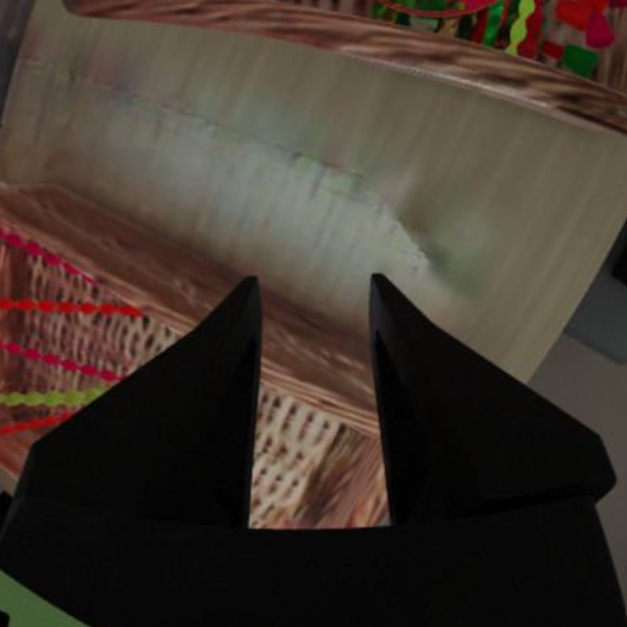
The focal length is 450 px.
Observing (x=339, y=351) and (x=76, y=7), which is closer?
(x=76, y=7)

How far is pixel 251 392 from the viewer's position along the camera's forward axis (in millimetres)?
105

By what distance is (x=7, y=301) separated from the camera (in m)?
0.30

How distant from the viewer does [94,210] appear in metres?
0.34

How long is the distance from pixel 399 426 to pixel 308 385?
0.16 meters

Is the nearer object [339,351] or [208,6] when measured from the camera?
[208,6]

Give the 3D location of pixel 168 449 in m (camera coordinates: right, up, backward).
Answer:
(-0.017, -0.017, -0.051)

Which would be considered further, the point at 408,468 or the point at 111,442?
the point at 408,468

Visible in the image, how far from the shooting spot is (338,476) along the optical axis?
39.0cm

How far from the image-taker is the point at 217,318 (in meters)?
0.09

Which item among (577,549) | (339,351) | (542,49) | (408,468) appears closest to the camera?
(577,549)

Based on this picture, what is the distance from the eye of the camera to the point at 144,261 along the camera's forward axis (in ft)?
0.97

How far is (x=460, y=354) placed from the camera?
0.07 m

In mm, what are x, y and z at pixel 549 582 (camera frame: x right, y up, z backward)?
(23, -28, -36)

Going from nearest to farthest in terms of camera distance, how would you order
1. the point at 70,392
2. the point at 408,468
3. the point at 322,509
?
1. the point at 408,468
2. the point at 70,392
3. the point at 322,509

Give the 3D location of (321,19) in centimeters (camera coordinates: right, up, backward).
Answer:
(0.4, 14.2, -18.4)

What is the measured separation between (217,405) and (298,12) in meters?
0.20

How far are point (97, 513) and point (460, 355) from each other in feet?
0.19

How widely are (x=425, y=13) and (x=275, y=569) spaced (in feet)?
0.89

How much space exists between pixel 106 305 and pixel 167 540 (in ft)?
1.15

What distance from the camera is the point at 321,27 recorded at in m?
0.19

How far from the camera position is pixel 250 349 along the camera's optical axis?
0.11 metres

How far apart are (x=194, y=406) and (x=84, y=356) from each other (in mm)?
413
